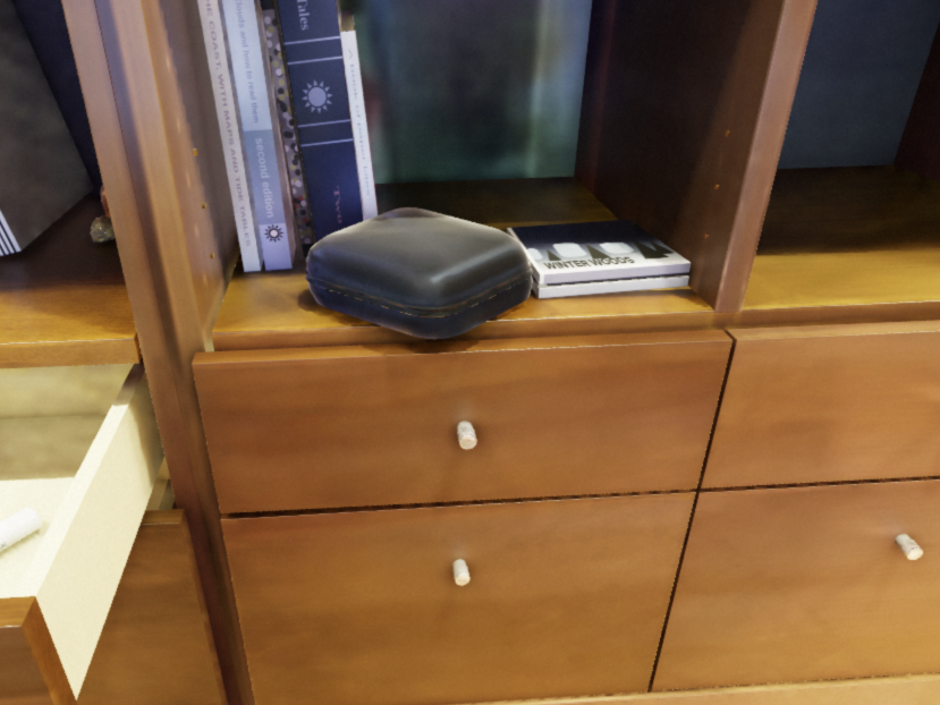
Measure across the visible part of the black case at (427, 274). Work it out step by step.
True span ≈ 14.2 cm
Edge pixels: (314, 244), (524, 300)
Span in the image = √((524 − 314)² + (300 − 244)²) = 217 px
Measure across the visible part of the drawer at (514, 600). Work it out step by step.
True span ≈ 34.5 cm
Edge pixels: (239, 615), (671, 593)
Span in the image = √((671 − 239)² + (615 − 593)²) = 433 px
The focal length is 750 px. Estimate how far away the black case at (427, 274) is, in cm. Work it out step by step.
Depth = focal length × true span ÷ span in the image = 750 × 14.2 ÷ 217 = 49.1 cm
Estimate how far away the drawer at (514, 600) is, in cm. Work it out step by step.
Depth = focal length × true span ÷ span in the image = 750 × 34.5 ÷ 433 = 59.8 cm
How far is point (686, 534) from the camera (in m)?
0.574
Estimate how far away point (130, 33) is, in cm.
38.2
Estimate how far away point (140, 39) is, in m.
0.384
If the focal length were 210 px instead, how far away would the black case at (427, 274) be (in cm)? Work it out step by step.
Depth = focal length × true span ÷ span in the image = 210 × 14.2 ÷ 217 = 13.7 cm
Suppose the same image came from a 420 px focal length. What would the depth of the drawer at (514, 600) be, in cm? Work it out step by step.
Depth = focal length × true span ÷ span in the image = 420 × 34.5 ÷ 433 = 33.5 cm
